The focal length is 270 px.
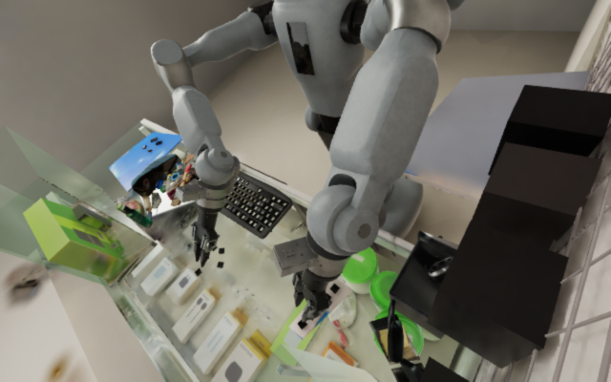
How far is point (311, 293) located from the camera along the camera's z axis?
46.3 cm

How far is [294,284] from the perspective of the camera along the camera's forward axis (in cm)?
53.4

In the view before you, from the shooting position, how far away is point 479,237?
28.8cm

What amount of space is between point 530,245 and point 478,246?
0.046 meters

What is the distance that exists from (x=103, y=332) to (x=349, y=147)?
239.9 centimetres

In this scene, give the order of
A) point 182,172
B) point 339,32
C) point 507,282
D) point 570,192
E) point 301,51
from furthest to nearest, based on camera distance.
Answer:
point 182,172 → point 301,51 → point 339,32 → point 570,192 → point 507,282

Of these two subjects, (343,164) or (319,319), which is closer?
(343,164)

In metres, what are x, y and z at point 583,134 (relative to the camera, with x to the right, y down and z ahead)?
(0.324, -0.066, 0.309)

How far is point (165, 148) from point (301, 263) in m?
1.122

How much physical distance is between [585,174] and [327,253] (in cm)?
30.7

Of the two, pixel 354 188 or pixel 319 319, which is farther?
pixel 319 319

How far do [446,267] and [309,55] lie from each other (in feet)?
2.151

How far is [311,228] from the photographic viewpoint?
0.348m

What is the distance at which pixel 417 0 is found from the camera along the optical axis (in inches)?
12.13

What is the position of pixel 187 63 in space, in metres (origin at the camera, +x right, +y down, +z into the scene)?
(-0.331, -0.358, 0.745)

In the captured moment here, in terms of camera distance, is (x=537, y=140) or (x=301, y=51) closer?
(x=537, y=140)

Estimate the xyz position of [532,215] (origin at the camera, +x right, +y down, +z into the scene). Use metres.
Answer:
(0.266, 0.029, 0.311)

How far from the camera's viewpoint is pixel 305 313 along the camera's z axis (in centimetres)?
50.0

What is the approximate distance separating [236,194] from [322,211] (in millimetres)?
633

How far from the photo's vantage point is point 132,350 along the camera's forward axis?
1.741 m

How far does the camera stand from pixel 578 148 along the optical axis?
12.87 inches

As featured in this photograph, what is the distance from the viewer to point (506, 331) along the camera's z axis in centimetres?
24.0

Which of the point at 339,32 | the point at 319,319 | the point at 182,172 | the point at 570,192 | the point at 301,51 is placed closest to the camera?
the point at 570,192
